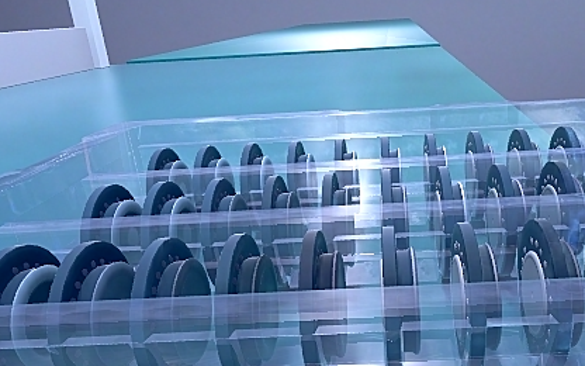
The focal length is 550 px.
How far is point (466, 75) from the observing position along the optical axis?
74.2cm

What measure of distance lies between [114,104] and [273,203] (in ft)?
1.956

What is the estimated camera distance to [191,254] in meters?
0.165

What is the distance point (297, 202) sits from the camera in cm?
20.2

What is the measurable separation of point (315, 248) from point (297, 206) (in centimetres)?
6.9

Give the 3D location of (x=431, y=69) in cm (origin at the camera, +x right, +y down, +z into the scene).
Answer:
(21.6, -17.6, 83.8)

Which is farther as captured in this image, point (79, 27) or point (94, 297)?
point (79, 27)

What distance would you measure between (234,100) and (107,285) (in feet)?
1.811

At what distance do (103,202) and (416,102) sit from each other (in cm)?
42.6

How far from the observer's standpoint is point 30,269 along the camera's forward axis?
15.8 cm

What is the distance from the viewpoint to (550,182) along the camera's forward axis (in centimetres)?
18.2

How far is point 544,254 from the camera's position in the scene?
0.124 m

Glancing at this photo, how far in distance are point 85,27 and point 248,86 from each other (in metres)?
0.671

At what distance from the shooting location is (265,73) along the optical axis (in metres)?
0.962

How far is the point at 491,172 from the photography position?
188 mm

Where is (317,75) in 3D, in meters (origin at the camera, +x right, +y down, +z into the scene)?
(0.042, -0.170, 0.881)

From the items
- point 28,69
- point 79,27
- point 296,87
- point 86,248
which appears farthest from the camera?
point 79,27

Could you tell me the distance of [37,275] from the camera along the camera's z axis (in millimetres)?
154

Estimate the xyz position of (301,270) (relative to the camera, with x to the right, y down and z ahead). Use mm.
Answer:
(2, 21, 129)

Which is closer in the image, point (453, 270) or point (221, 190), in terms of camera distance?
point (453, 270)

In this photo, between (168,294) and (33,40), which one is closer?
(168,294)

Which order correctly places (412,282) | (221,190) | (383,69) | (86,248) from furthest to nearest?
(383,69)
(221,190)
(86,248)
(412,282)
